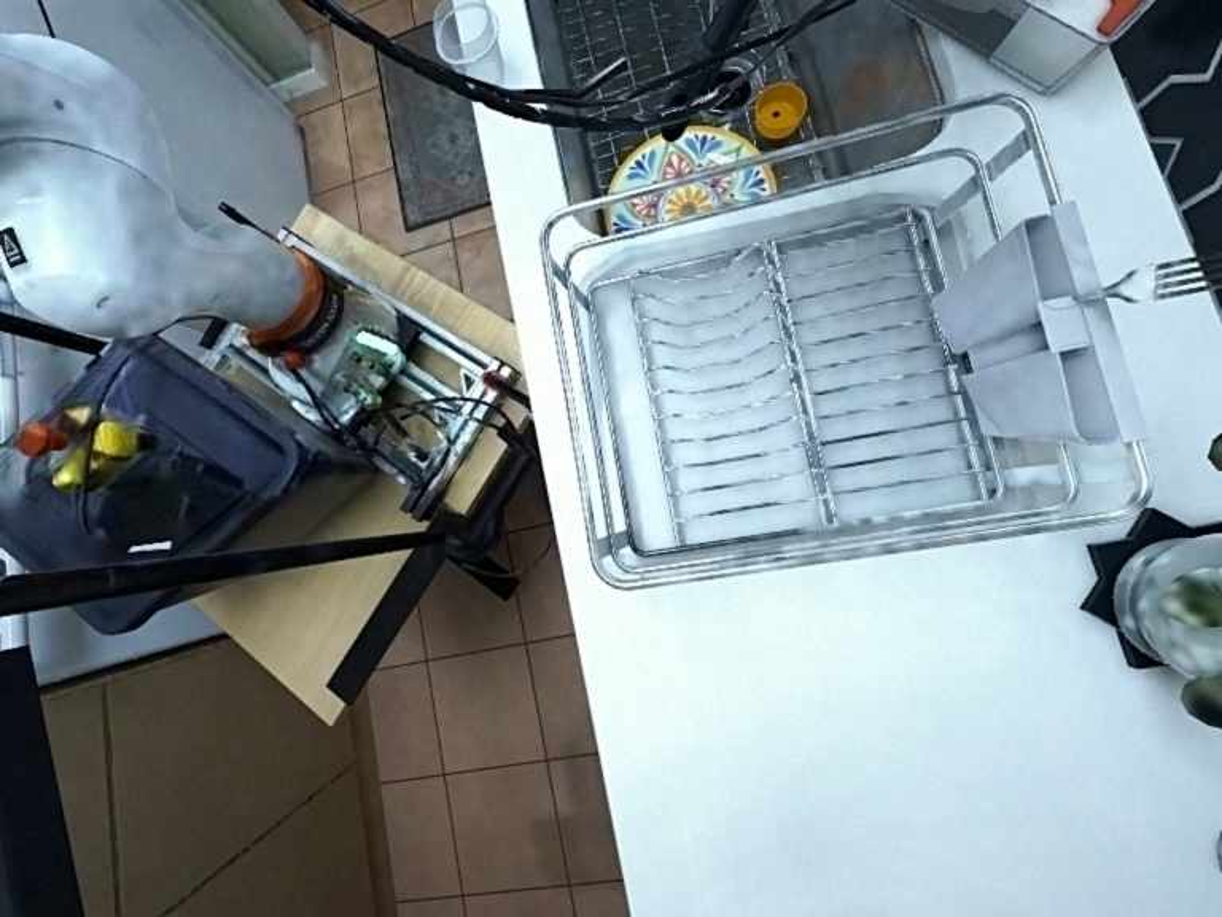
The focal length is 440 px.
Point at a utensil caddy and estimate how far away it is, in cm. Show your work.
Location: (1012, 325)
Edges: (999, 240), (1063, 442)
Size in the image = sqrt((1063 - 999)**2 + (442 - 240)**2) = 212 px
Physical size ~ 15.4 cm
Distance from the camera = focal length * physical size / size in the image = 440 * 15.4 / 212 = 32.0 cm
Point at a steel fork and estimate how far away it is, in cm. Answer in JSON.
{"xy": [1138, 285], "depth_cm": 25.9}
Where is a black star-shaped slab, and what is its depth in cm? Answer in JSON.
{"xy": [1148, 534], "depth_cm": 38.3}
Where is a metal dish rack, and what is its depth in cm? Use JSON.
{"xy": [1054, 476], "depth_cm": 34.4}
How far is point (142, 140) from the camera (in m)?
0.392
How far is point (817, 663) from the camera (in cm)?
42.4
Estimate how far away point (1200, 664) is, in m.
0.315
